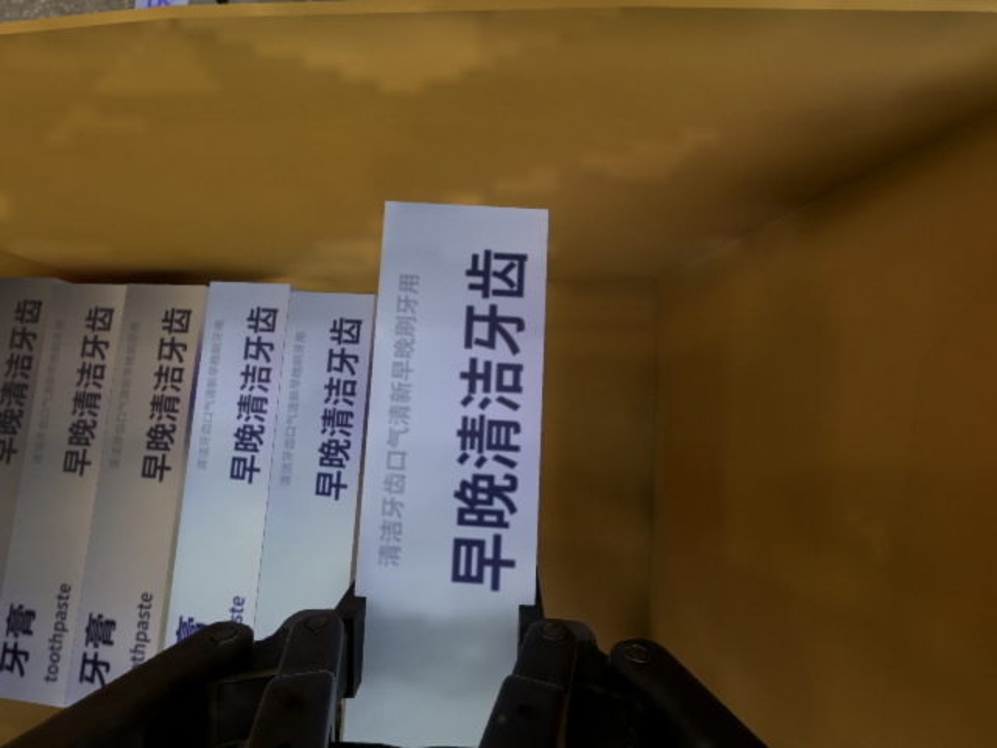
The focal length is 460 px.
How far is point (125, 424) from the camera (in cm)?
25.4
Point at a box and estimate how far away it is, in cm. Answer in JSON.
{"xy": [429, 529], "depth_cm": 12.6}
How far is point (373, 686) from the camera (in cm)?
12.1
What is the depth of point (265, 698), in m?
0.079
